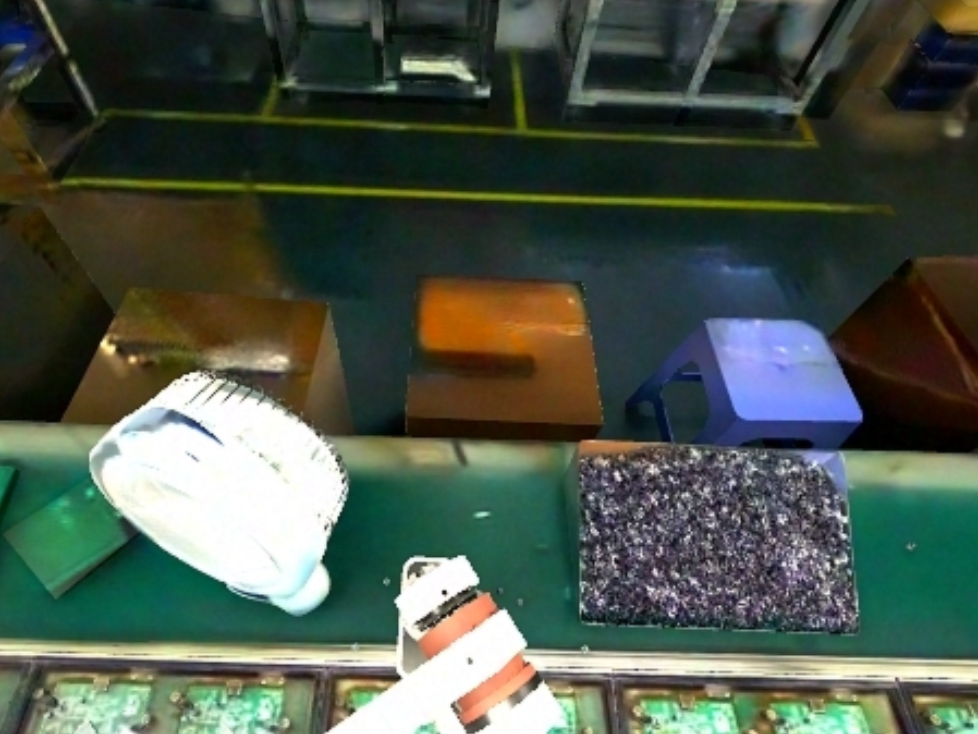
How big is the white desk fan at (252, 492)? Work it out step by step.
Real size ≈ 21.0 cm
Opposite edges: (134, 413), (326, 541)
Size in pixels = √((326 - 134)² + (541 - 413)²) = 231 px
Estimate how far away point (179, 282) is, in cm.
190.8
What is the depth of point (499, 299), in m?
1.193
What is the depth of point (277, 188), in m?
2.188
